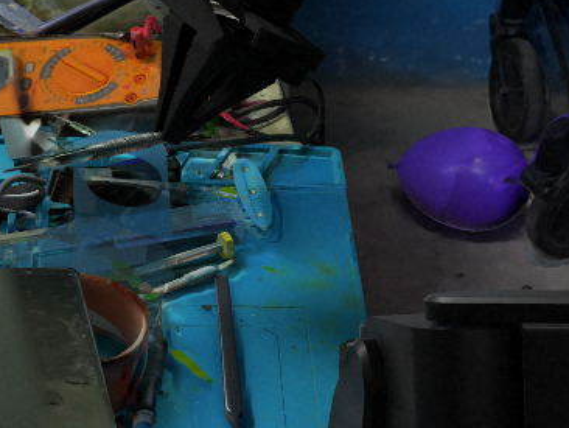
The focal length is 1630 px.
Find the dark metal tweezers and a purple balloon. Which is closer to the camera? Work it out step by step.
Dark metal tweezers: pixel (224, 341), depth ~ 102.5 cm
Purple balloon: pixel (456, 161), depth ~ 237.8 cm
Compare the depths: 102.5 < 237.8
Closer: dark metal tweezers
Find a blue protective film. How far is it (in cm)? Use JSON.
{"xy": [151, 220], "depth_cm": 108.1}
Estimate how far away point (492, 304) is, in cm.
61.8
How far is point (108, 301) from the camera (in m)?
1.007
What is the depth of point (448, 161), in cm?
238.1
